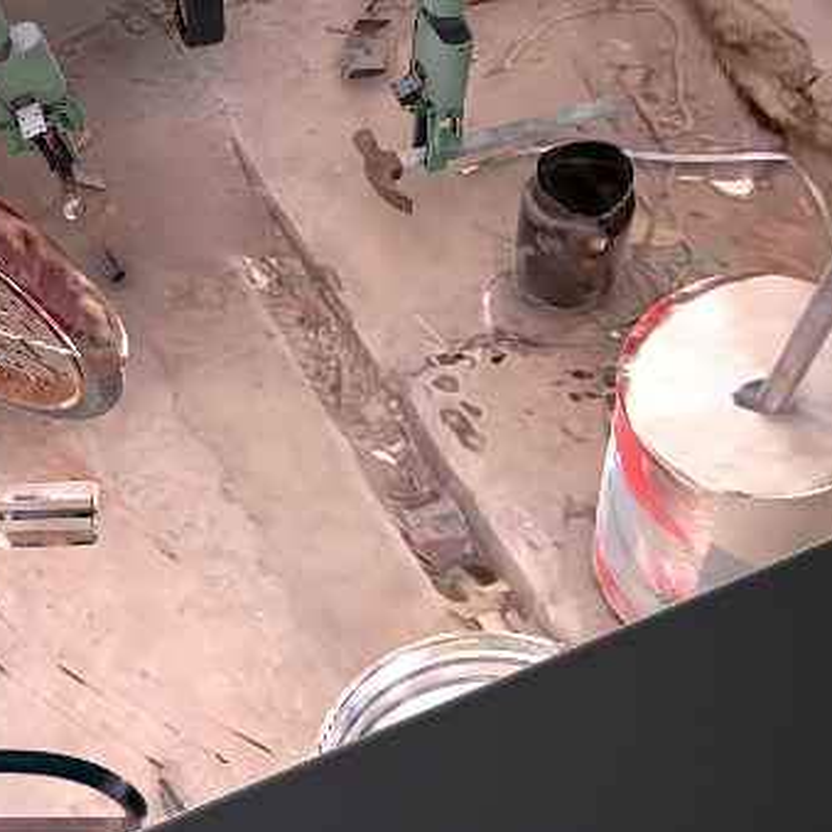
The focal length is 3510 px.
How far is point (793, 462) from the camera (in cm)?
346.6
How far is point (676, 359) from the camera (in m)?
3.55
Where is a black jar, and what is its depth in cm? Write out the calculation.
Pixel: (548, 268)
Edges: (564, 308), (585, 140)
Apparent span = √((585 - 564)² + (308 - 140)²) = 169 px
Physical span ≈ 19.7 cm
Depth = focal length · physical span / apparent span = 3510 · 19.7 / 169 = 409.2 cm
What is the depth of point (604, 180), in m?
4.01
